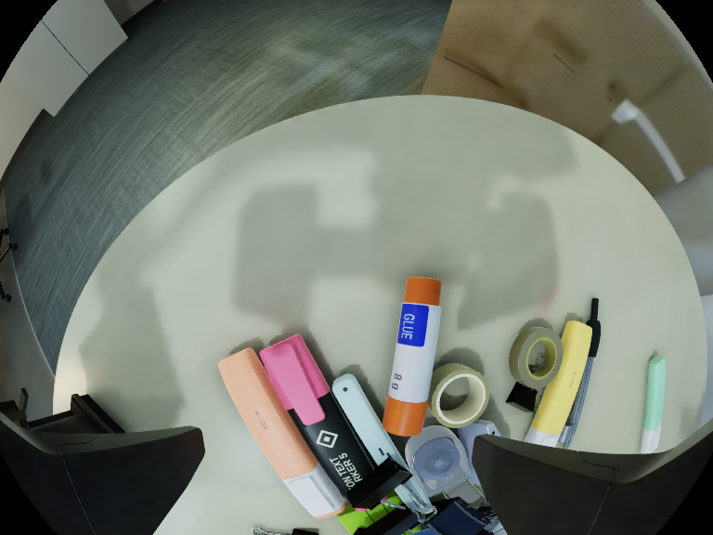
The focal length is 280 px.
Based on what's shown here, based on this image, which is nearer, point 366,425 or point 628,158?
point 366,425

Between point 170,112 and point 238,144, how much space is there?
4.552ft

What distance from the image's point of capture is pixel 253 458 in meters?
0.131

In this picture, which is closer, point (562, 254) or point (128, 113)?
point (562, 254)

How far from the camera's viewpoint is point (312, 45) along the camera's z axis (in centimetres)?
109.5

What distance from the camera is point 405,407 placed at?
0.119 metres

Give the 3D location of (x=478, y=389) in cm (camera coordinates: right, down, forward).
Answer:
(6.6, 6.6, 13.0)

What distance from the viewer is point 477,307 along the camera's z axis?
14.9cm

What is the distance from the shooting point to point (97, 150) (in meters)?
0.977

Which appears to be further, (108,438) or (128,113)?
(128,113)

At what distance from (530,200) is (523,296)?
0.222 ft

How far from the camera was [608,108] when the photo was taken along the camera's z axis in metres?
0.324

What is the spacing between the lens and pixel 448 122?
168mm

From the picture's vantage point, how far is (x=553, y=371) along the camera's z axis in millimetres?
133

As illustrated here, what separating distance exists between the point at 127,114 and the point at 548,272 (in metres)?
1.885

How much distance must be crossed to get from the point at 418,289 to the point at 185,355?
0.458 ft

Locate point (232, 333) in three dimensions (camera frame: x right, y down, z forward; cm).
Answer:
(-7.0, 3.7, 14.2)
